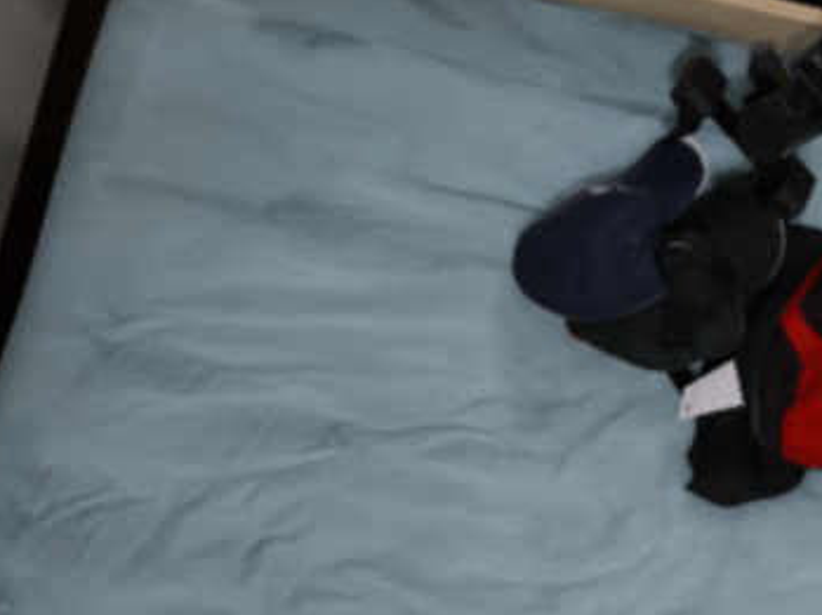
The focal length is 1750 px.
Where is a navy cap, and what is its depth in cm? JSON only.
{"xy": [613, 217], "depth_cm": 175.8}
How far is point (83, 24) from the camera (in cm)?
285.6
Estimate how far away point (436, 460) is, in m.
1.948
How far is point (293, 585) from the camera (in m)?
1.960
